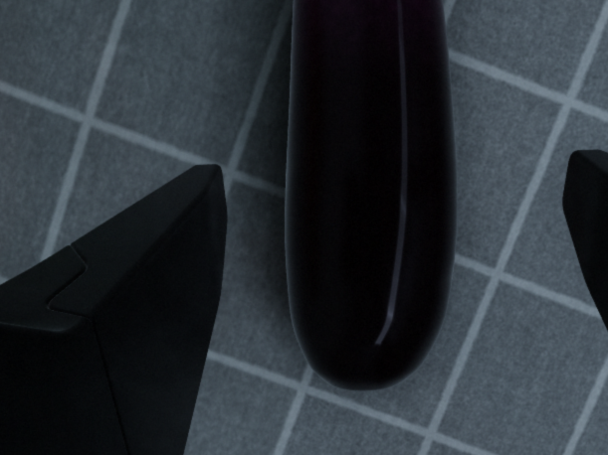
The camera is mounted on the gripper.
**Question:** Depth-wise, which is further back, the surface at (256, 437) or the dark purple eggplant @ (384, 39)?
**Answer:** the surface at (256, 437)

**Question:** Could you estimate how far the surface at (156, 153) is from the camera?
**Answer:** 177 millimeters

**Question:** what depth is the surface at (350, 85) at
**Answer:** 139 millimeters

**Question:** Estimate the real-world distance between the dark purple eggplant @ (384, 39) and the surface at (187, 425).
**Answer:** 85 millimeters

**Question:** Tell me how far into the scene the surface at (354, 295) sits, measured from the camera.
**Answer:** 144 millimeters

